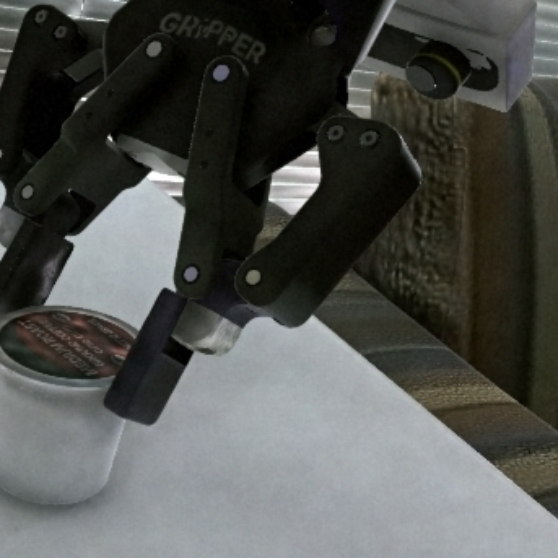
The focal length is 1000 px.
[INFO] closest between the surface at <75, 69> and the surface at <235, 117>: surface at <235, 117>
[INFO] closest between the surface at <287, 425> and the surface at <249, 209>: surface at <249, 209>
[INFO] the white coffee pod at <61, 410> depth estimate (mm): 279
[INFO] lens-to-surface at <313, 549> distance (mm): 307
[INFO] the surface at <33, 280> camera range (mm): 306
